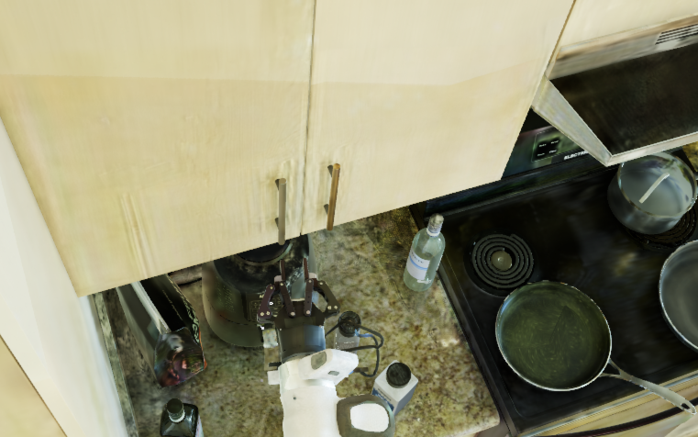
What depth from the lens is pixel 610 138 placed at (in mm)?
1550

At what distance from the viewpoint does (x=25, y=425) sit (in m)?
1.039

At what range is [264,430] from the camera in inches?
84.21

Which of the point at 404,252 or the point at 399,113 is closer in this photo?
the point at 399,113

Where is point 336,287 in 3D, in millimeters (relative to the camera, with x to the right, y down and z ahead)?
(-32, 171, 2325)

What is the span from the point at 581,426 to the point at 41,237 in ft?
4.944

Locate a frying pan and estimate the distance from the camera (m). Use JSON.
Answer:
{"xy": [563, 355], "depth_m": 2.211}

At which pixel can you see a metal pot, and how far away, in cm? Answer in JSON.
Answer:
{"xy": [633, 218], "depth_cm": 235.1}

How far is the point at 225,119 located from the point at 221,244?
0.370 metres

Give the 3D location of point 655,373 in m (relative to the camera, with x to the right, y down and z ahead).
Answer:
(0.722, 0.364, 2.220)

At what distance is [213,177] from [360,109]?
0.816 ft

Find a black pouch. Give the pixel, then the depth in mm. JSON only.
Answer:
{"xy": [155, 317], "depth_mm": 1910}

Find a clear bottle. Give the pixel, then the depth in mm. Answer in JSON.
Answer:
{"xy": [423, 250], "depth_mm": 2159}

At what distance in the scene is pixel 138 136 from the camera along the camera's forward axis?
1.294 meters

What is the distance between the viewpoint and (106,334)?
2.109 m

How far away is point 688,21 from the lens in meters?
1.533

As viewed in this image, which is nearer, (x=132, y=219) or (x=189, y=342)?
(x=132, y=219)

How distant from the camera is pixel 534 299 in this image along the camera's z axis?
2.274 metres

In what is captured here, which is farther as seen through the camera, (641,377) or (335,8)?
(641,377)

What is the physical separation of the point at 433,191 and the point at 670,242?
960mm

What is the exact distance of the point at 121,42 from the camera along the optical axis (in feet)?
3.687
